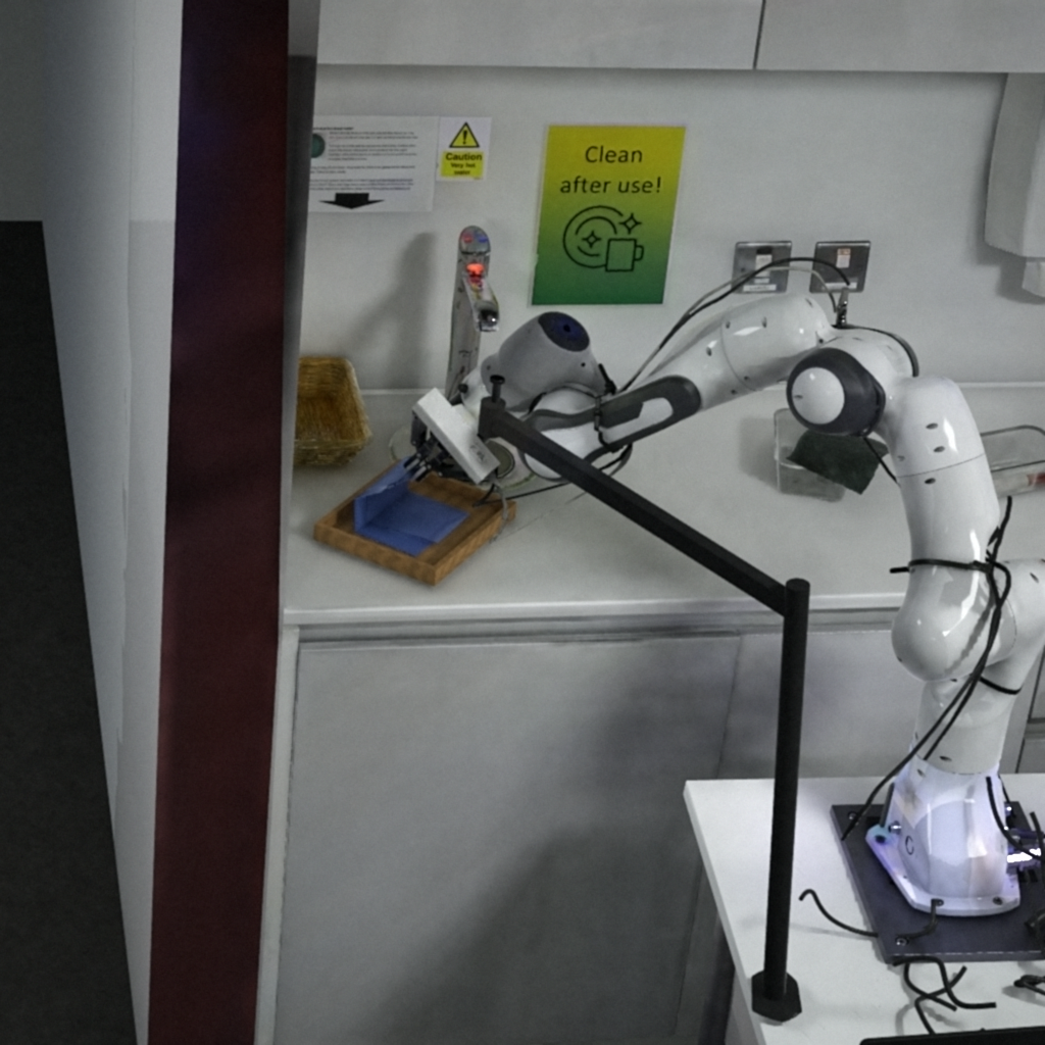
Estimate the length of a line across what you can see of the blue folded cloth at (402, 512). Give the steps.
Physical size ≈ 11.4 cm
Edges: (374, 482), (431, 543)
Apparent size = √((431 - 374)² + (543 - 482)²) = 83 px
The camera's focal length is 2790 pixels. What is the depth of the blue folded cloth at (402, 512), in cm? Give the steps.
Depth = focal length · physical size / apparent size = 2790 · 11.4 / 83 = 383.2 cm
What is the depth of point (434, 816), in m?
3.84
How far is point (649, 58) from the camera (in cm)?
362.3
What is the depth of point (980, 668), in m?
3.25
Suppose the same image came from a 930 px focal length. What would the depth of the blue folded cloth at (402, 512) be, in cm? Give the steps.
Depth = focal length · physical size / apparent size = 930 · 11.4 / 83 = 127.7 cm
